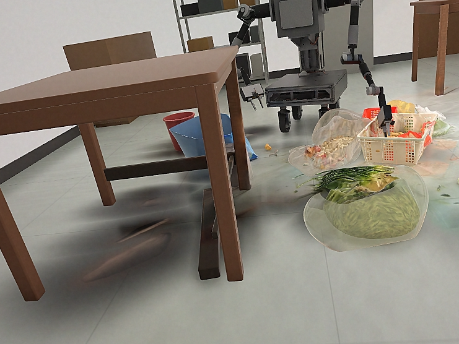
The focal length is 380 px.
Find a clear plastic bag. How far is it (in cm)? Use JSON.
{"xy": [379, 226], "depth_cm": 140.6}
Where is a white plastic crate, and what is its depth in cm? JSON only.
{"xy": [397, 143], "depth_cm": 205.5}
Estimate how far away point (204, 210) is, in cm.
183.8
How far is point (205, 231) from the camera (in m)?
1.654
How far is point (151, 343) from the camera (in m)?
1.183
